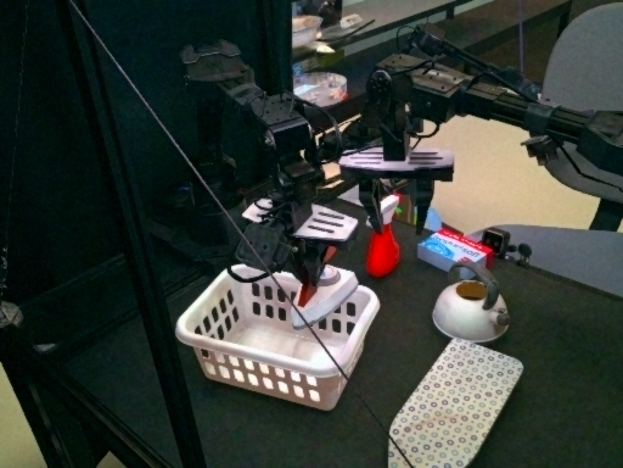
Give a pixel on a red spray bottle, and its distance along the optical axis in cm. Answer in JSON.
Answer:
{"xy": [383, 248], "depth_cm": 112.1}

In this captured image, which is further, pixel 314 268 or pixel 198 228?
pixel 198 228

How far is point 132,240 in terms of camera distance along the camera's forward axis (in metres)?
0.519

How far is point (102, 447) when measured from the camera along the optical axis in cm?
143.2

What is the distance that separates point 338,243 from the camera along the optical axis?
72.8 centimetres

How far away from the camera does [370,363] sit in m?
0.947

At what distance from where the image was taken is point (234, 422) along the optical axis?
0.863 m

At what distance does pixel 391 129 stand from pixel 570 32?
103.9cm

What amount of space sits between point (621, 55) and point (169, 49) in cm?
108.8

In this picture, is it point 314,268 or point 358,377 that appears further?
point 358,377

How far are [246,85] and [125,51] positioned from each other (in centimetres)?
53.5

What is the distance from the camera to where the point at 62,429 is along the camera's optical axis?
1196 mm

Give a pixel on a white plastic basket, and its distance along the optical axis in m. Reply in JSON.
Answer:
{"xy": [252, 354], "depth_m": 0.821}

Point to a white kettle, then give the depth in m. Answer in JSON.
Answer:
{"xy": [482, 319], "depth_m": 0.944}

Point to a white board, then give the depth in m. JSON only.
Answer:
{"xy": [481, 395], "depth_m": 0.827}

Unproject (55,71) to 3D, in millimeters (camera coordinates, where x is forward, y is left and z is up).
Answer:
(1055, 458, 290)

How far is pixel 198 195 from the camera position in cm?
118.5

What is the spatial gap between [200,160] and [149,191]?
0.909 ft

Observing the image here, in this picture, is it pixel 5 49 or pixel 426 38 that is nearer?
pixel 5 49

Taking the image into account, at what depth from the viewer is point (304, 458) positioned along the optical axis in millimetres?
800

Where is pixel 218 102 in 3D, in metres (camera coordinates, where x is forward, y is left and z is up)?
(1.035, 0.163, 0.229)
